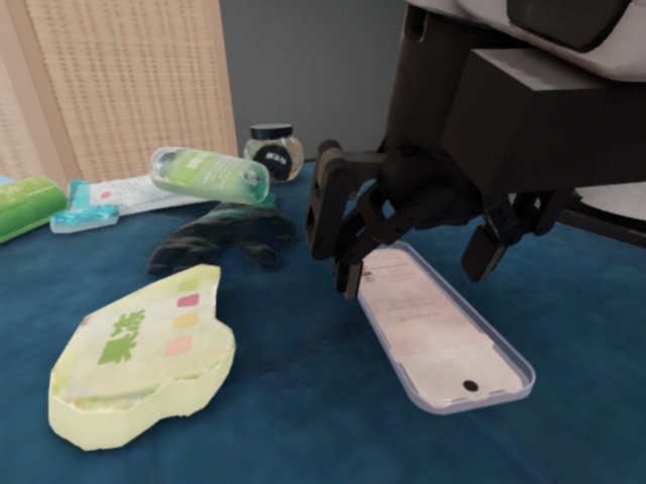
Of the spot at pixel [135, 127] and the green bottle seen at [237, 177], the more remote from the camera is the spot at pixel [135, 127].
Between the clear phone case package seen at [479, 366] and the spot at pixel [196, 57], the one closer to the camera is the clear phone case package seen at [479, 366].
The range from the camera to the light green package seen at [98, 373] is 0.165 m.
